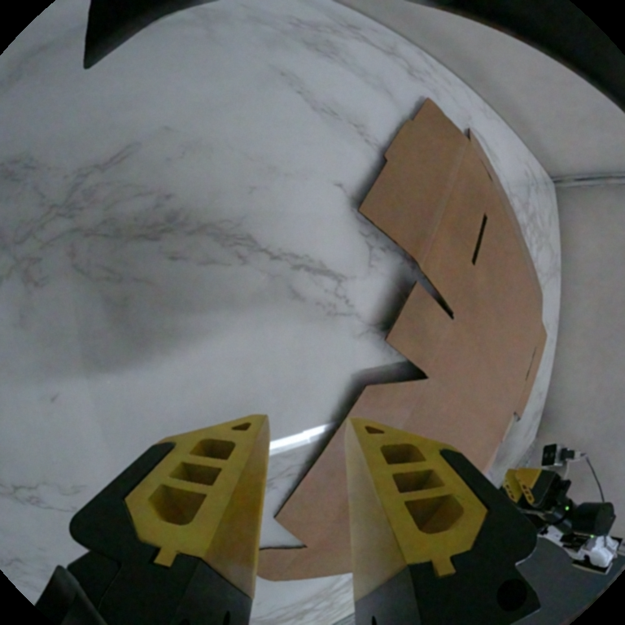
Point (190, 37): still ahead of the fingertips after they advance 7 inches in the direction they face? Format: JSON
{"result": false}
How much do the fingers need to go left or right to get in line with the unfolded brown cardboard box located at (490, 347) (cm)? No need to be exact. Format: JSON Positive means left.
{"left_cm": -17}
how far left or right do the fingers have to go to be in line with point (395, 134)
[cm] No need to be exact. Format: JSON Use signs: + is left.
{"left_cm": -6}
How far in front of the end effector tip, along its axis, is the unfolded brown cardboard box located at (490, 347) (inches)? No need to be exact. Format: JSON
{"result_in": 5}
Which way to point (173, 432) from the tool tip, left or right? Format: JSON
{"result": "left"}
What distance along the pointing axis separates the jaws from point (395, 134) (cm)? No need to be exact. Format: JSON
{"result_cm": 13}
